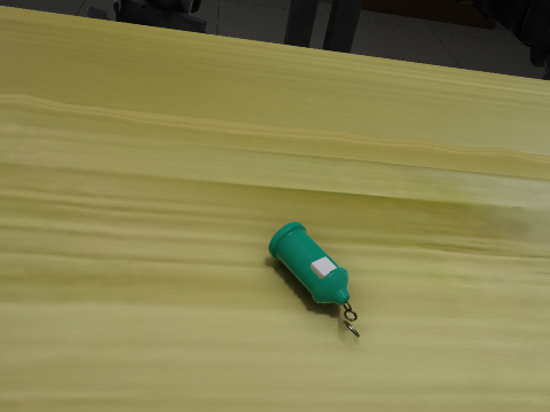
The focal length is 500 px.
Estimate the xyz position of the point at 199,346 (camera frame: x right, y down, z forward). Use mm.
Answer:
(-27, 51, 184)

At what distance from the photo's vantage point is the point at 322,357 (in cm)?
18.8

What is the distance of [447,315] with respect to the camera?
0.699ft

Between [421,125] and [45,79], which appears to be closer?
[45,79]

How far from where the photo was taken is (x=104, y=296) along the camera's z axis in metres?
0.194

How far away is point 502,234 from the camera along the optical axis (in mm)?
262

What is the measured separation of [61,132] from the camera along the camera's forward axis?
0.886ft

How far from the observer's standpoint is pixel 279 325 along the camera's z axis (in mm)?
196

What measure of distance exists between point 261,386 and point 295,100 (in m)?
0.213

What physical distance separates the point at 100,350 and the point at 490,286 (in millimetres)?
171

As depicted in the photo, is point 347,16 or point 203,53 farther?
point 347,16

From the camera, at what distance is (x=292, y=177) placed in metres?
0.271

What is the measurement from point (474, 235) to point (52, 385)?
20.4 centimetres

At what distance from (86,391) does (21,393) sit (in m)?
0.019

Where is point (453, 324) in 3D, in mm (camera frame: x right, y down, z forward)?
(76, 50, 210)

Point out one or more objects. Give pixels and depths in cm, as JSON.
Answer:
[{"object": "green charm", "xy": [320, 284], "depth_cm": 19.4}]

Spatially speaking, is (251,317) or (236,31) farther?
(236,31)

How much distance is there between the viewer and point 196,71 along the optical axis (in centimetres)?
34.8
